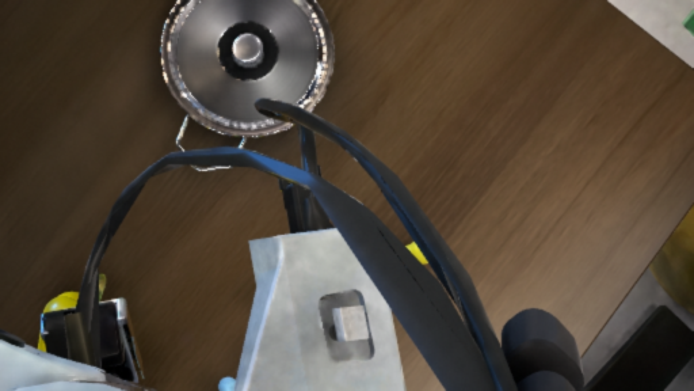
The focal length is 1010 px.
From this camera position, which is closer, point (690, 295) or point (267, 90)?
point (267, 90)

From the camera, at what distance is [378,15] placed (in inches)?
24.52

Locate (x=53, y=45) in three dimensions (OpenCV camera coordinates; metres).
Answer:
(-0.175, -0.089, 0.603)

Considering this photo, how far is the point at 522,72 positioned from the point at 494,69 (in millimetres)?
18

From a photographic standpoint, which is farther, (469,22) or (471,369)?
(469,22)

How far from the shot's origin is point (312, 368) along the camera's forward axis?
0.30m

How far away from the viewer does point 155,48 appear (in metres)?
0.61

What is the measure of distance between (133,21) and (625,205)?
320 millimetres

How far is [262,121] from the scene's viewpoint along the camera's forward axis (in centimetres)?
57.9

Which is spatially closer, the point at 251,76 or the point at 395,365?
the point at 395,365

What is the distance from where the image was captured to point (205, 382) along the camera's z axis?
585 mm

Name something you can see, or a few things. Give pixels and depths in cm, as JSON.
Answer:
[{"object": "silver pot", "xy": [166, 35], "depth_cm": 57.8}]

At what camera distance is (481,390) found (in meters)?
0.19

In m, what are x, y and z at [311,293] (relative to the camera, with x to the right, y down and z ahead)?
(-0.011, 0.030, 0.305)

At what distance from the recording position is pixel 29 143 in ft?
1.95

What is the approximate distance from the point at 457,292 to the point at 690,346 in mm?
1176

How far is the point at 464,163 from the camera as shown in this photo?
61.6cm

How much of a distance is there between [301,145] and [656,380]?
107.2 cm
